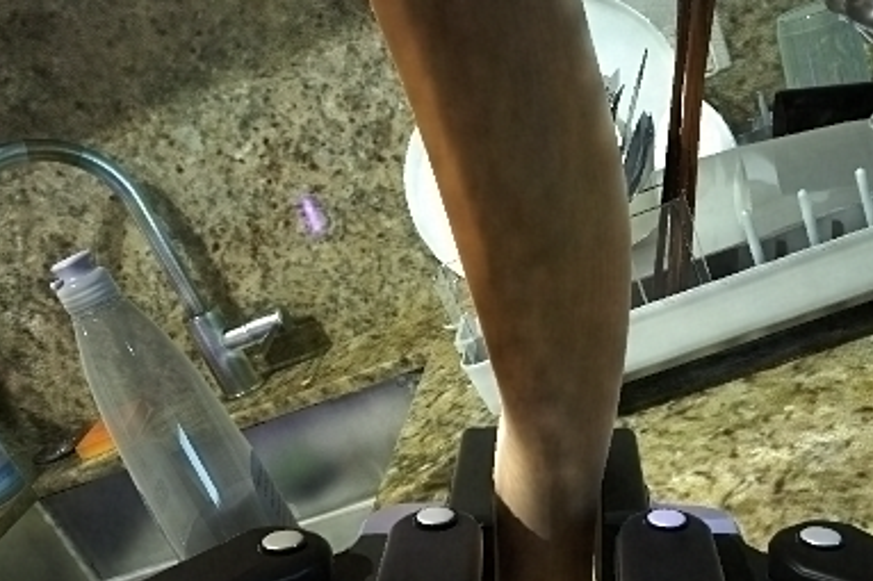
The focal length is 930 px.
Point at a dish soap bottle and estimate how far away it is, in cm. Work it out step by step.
Location: (165, 431)
Edges: (122, 457), (220, 401)
Apparent span = sqrt((220 - 122)**2 + (457 - 401)**2) = 113 px
Actual span ~ 6.2 cm
Depth = focal length * actual span / apparent span = 930 * 6.2 / 113 = 51.0 cm
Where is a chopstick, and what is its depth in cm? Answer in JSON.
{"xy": [682, 174], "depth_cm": 61.2}
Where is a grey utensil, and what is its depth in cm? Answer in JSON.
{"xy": [646, 174], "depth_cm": 58.2}
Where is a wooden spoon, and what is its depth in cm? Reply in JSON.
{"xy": [529, 101], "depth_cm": 9.3}
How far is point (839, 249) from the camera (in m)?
0.610
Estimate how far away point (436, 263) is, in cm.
108.4
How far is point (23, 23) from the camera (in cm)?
99.7
